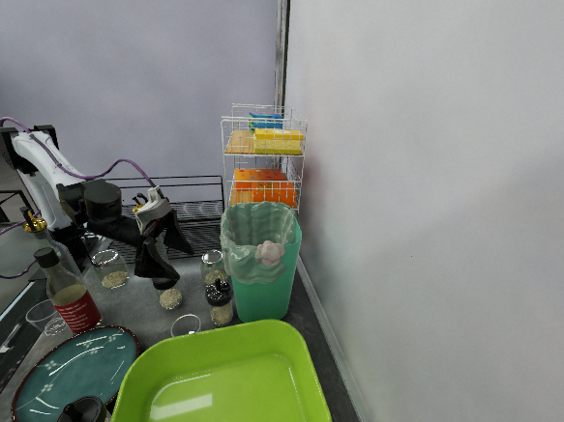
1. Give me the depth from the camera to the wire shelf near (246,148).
~63.4cm
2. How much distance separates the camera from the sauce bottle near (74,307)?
~52.9cm
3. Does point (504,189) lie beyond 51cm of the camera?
No
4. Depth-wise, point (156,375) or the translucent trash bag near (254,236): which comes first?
Point (156,375)
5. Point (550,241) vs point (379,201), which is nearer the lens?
Point (550,241)
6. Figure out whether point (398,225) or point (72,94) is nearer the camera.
Point (398,225)
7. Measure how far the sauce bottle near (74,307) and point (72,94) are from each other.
~74.4cm
